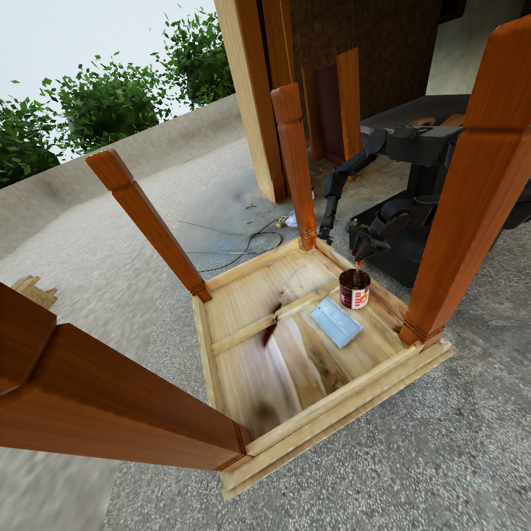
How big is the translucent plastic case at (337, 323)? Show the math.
Physical span: about 17.6 cm
Endpoints: (318, 304), (352, 338)
Span in the image = sqrt((352 - 318)^2 + (338 - 304)^2) = 48 px
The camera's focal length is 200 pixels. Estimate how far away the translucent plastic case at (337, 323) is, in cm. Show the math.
Depth = focal length * physical span / span in the image = 200 * 17.6 / 48 = 73.3 cm
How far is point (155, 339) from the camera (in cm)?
149.5
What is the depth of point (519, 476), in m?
0.64
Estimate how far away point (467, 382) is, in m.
0.84
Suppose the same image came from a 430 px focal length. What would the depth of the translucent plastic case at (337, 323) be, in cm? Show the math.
Depth = focal length * physical span / span in the image = 430 * 17.6 / 48 = 157.7 cm
